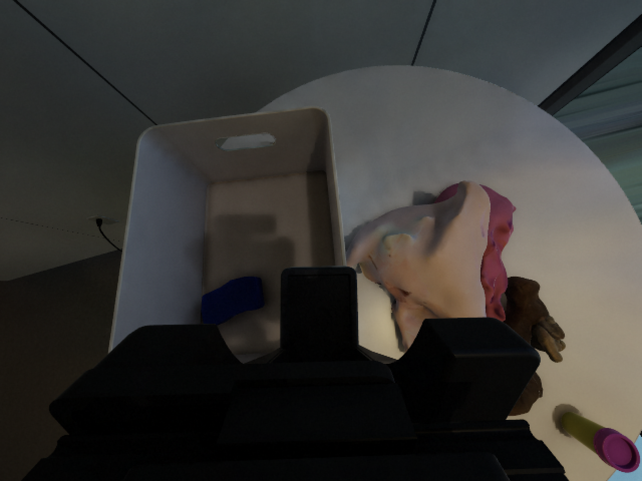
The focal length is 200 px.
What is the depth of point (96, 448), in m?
0.033
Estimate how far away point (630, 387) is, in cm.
32.3
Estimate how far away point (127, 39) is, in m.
0.508
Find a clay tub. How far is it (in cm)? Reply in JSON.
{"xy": [579, 426], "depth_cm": 29.6}
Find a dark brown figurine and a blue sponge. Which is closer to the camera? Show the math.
Dark brown figurine: at (535, 332), depth ≈ 32.0 cm
Blue sponge: at (246, 287), depth ≈ 36.3 cm
Depths: 32.0 < 36.3
Answer: dark brown figurine
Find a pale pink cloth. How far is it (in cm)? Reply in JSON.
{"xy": [444, 278], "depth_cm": 27.7}
